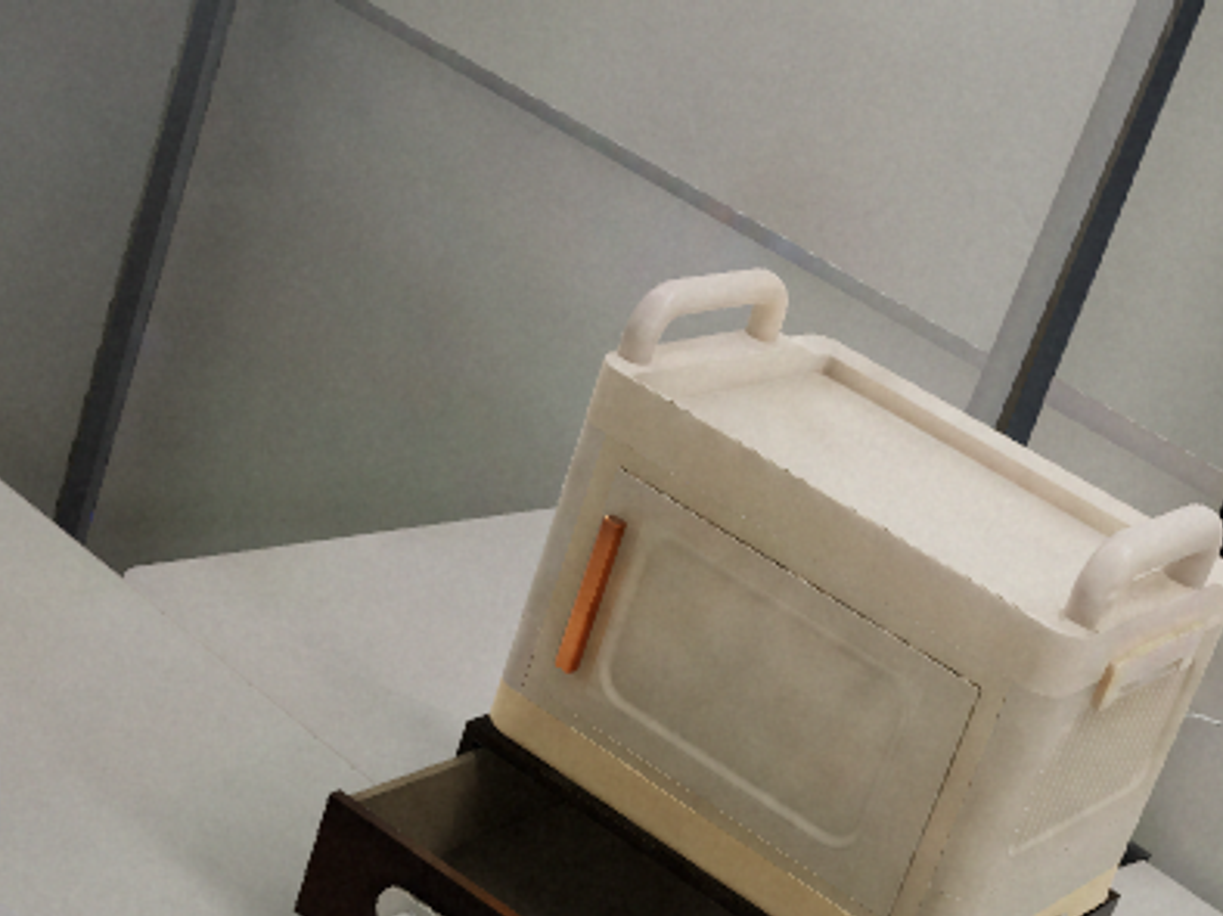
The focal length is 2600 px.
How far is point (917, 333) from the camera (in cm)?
230.9
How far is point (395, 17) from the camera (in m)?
2.597
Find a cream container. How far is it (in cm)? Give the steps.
Location: (833, 641)
Edge pixels: (562, 490), (1145, 804)
Apparent size = √((1145 - 562)² + (804 - 490)²) = 662 px
Actual size ≈ 40.2 cm
Distance from the camera = focal length × actual size / apparent size = 2600 × 40.2 / 662 = 157.9 cm
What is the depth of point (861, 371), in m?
1.679
